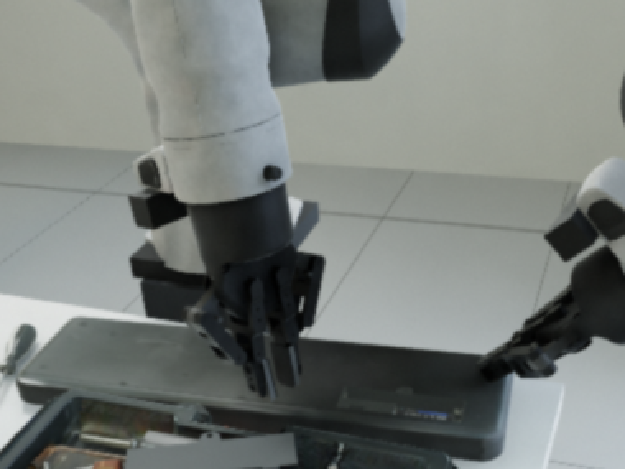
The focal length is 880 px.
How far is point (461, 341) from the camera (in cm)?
236.5
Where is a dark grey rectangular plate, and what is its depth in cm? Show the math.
Position in the image: (270, 455)
Edges: (125, 462), (294, 445)
Apparent size = √((294 − 125)² + (462 − 445)²) = 170 px
True size ≈ 10.7 cm
Depth = focal length × true size ÷ apparent size = 880 × 10.7 ÷ 170 = 55.4 cm
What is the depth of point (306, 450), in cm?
60.8
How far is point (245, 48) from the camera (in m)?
0.575
